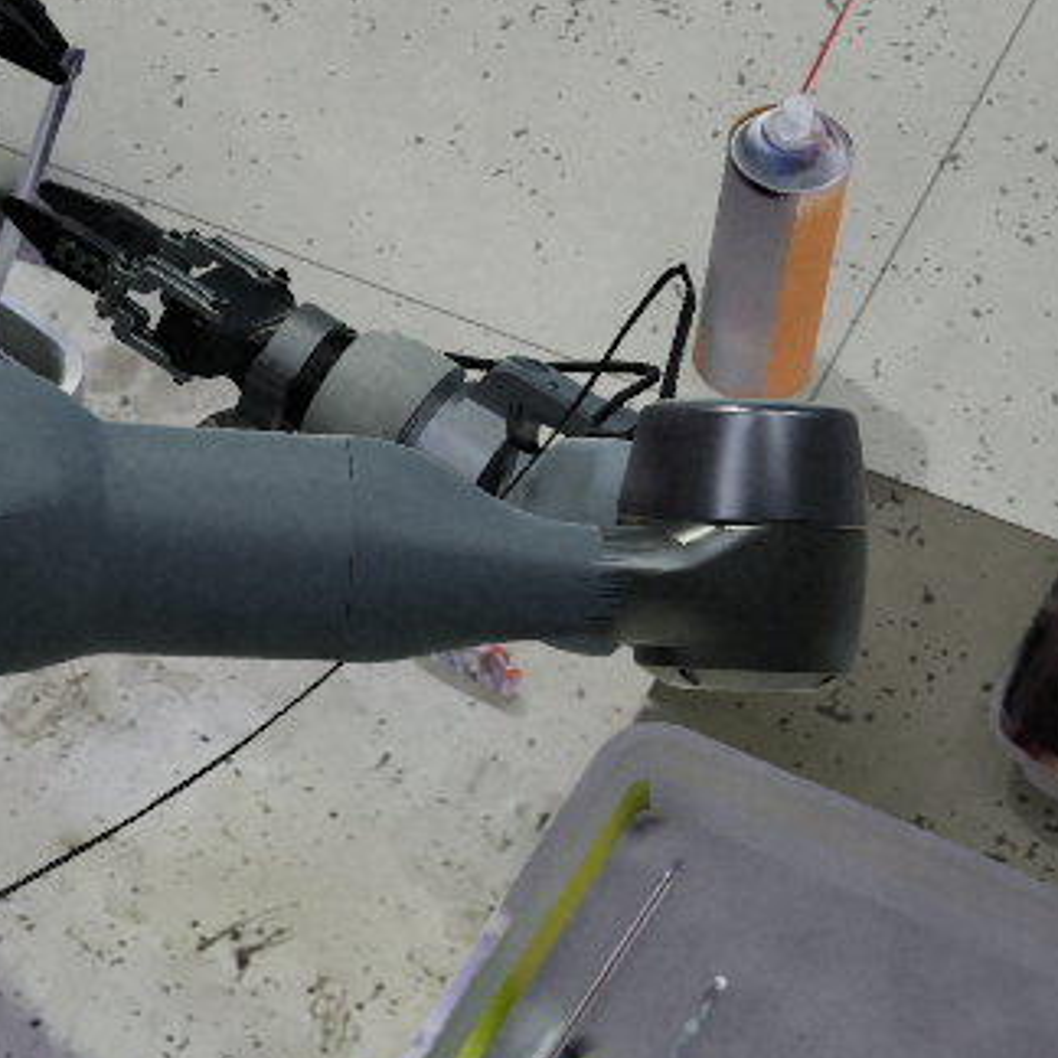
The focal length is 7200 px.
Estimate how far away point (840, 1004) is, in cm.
357.5
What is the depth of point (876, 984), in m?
3.58
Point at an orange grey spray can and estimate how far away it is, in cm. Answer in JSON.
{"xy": [785, 148], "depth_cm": 372.9}
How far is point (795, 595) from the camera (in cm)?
276.0
